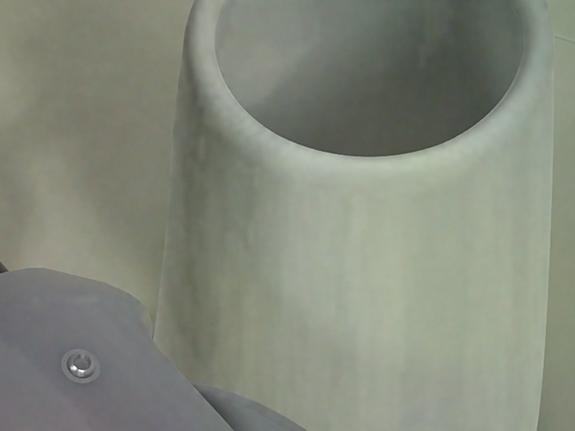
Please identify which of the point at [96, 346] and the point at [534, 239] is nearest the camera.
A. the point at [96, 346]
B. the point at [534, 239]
A
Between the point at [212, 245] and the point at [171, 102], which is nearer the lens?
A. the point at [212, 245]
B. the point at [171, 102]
A
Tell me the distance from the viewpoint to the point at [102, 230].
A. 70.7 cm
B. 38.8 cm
B
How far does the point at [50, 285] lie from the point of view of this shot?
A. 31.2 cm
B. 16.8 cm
B
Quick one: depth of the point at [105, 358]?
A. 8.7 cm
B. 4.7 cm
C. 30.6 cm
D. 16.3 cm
D
